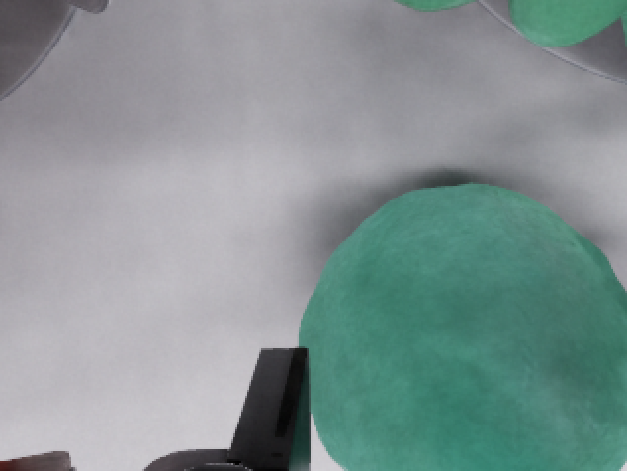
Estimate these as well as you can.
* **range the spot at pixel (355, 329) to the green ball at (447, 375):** 0.02m.
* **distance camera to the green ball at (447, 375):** 0.17m.
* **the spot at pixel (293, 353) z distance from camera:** 0.15m.
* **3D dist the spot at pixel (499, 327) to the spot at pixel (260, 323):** 0.08m.
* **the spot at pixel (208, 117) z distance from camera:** 0.21m.
